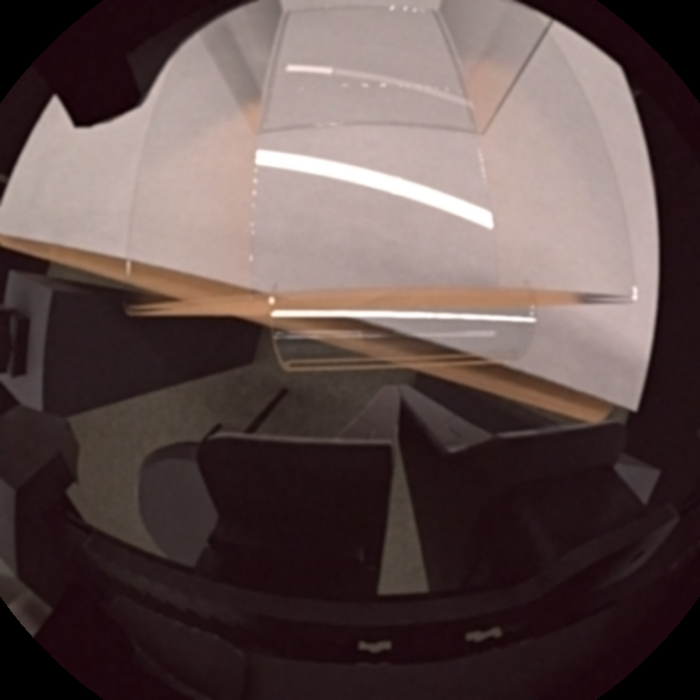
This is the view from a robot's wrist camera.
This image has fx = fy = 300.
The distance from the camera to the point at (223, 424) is 87.9 centimetres.
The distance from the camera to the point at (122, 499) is 92.1 centimetres.
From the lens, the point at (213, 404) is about 87.7 centimetres away.
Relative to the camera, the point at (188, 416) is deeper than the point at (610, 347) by 72.7 centimetres.
